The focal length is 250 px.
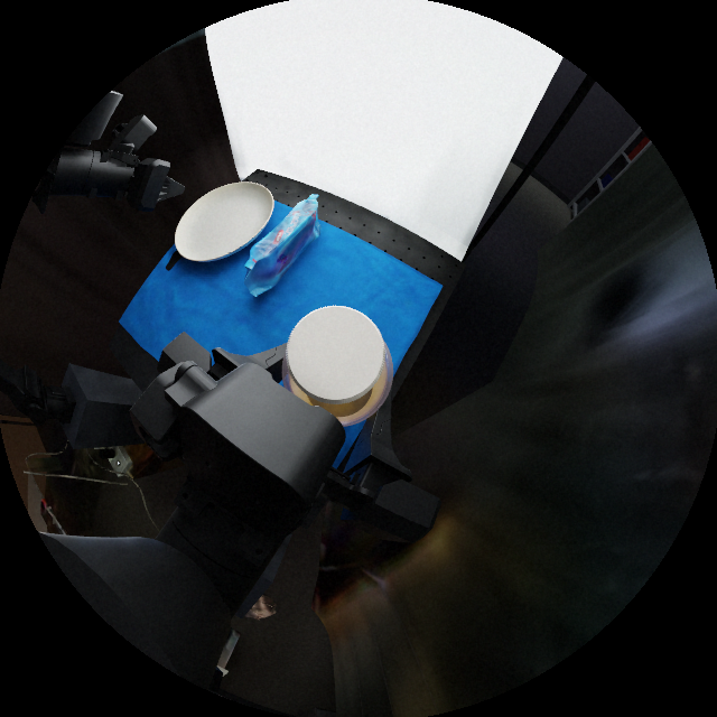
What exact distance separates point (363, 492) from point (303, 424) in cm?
6.8

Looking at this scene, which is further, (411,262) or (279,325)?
(411,262)

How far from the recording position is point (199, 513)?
0.257ft

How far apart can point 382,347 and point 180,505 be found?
0.375ft

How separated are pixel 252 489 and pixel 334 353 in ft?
0.189

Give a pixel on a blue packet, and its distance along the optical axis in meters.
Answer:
(287, 238), 0.304 meters

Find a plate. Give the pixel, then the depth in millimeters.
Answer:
(212, 227), 380 millimeters

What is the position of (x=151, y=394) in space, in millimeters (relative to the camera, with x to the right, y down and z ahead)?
(-69, 12, 63)

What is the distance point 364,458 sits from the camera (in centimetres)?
13.0

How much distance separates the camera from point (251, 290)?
331 millimetres

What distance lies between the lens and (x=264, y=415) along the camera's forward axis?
0.223 ft

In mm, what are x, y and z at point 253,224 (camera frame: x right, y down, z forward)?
(-190, -243, 384)

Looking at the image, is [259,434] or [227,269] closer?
[259,434]

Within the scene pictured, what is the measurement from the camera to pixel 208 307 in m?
0.349

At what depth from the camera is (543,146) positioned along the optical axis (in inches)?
8.01

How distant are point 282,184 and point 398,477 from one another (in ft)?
1.785

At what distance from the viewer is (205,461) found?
67mm

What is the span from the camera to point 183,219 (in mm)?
355

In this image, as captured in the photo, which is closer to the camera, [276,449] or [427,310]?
[276,449]
